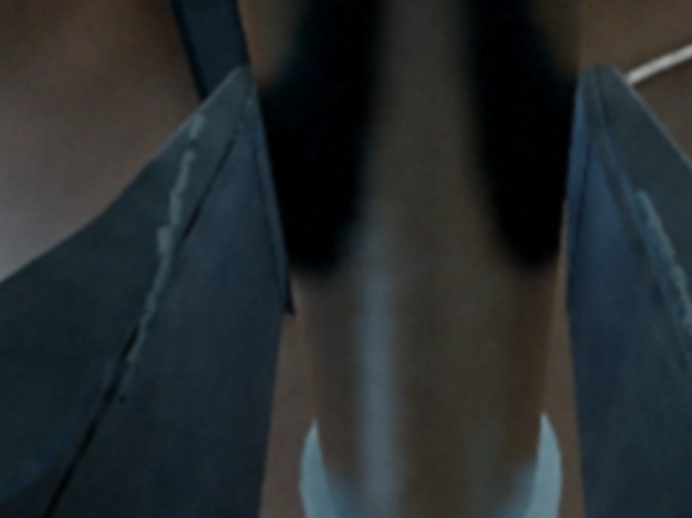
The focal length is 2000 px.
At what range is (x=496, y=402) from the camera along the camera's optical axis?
6.44 inches

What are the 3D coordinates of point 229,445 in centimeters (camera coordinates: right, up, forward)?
(-0.7, -1.2, 12.8)

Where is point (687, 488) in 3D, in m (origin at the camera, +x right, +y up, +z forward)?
(0.016, -0.011, 0.092)

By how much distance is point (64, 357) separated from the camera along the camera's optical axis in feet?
0.311

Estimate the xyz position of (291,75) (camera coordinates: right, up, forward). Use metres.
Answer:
(-0.003, 0.011, 0.118)

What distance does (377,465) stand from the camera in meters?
0.175

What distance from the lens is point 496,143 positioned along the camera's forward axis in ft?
0.402

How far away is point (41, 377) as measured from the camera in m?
0.092

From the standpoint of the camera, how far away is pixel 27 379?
9.2cm

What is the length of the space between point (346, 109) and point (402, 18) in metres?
0.012

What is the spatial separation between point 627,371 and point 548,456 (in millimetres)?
94

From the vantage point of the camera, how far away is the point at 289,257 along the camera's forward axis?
15.0 centimetres

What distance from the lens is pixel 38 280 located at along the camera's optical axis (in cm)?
10.5

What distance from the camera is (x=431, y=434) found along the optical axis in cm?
16.5
